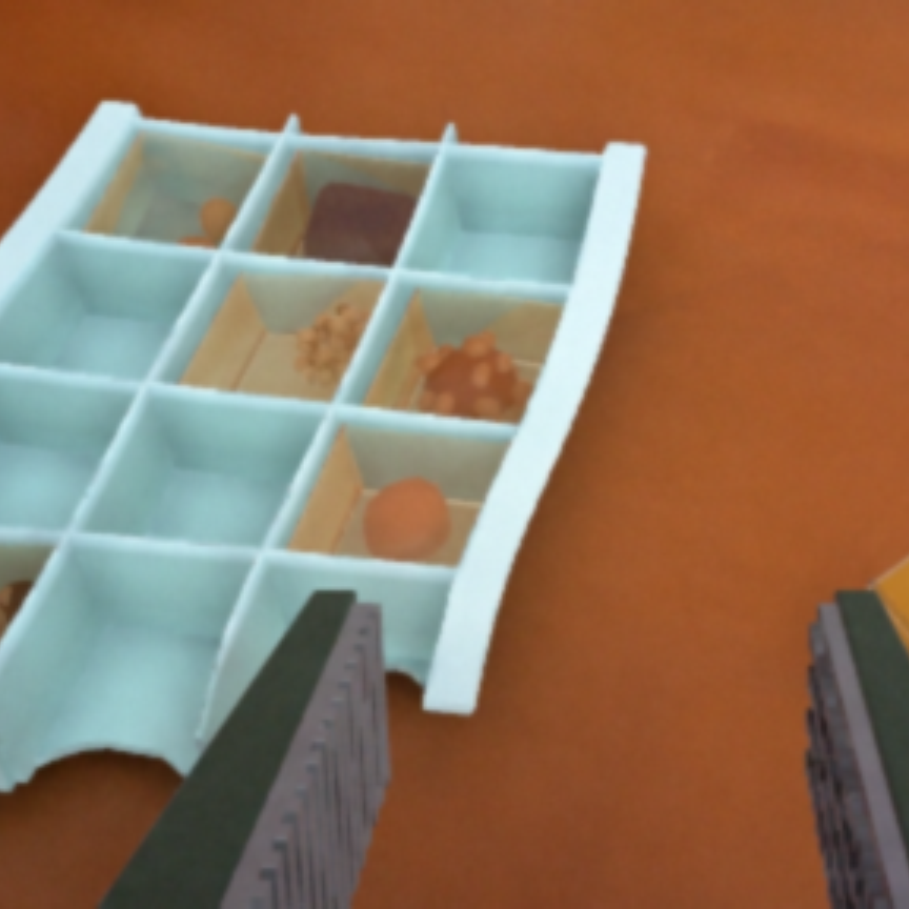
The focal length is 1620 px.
the light blue tray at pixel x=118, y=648 left-right offset from the fingertips - Left 8cm.
the spot at pixel x=661, y=904 alignment move from the tool axis - Right 1cm, down 5cm.
gripper advance to level with the light blue tray - 7cm.
distance from fingertips to the spot at pixel x=822, y=33 - 23cm.
the spot at pixel x=74, y=298 L/R of the jaws - Left.
Vertical direction from the gripper's centerline to the spot at pixel x=74, y=298 in wrist view - Up.
the spot at pixel x=661, y=904 depth estimate - 23cm.
